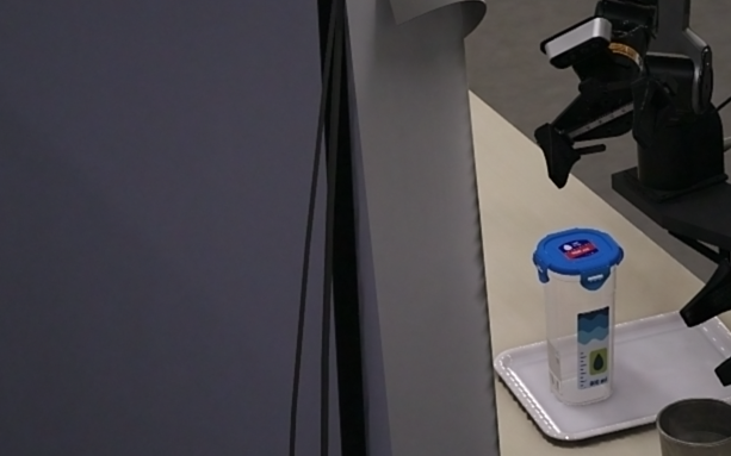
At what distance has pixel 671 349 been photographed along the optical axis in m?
4.463

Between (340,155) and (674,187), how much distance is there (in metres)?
1.234

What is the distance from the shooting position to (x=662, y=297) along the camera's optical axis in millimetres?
4565

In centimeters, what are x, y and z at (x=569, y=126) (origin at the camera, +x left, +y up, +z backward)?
(-21.3, 10.6, -436.4)

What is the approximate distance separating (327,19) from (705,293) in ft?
2.800

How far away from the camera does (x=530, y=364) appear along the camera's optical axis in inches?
175.11

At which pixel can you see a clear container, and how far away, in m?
[565, 311], 4.309 m

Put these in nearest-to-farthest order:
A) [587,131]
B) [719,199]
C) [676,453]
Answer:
[676,453]
[587,131]
[719,199]

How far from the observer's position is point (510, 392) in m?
4.406

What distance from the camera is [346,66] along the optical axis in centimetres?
346.9

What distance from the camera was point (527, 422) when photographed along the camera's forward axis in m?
4.353

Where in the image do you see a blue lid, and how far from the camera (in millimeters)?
(567, 255), 4303 millimeters

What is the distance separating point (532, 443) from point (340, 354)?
75.1 cm

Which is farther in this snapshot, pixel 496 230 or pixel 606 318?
pixel 496 230

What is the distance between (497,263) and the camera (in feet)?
15.234

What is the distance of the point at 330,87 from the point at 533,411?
0.952 metres

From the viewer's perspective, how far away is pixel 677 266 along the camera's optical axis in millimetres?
4622

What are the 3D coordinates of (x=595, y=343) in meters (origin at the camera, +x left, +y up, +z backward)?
(-0.239, -0.120, -4.334)

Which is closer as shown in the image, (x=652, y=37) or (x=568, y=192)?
(x=652, y=37)

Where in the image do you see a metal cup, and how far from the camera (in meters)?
[711, 450], 4.077 meters
